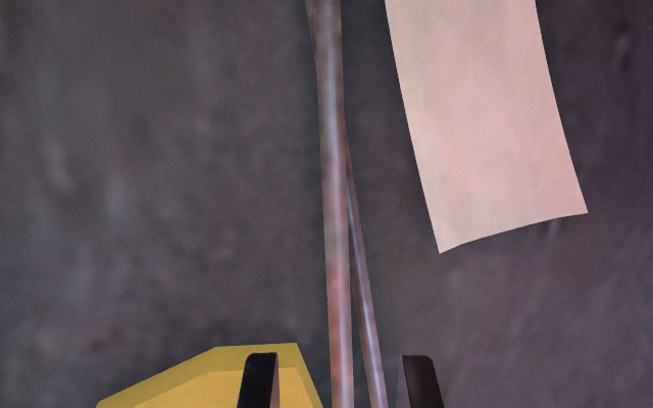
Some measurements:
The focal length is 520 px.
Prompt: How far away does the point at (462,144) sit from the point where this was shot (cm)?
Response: 15.5

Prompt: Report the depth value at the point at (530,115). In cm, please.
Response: 15.3

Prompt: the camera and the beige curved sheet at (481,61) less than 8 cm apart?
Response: No.

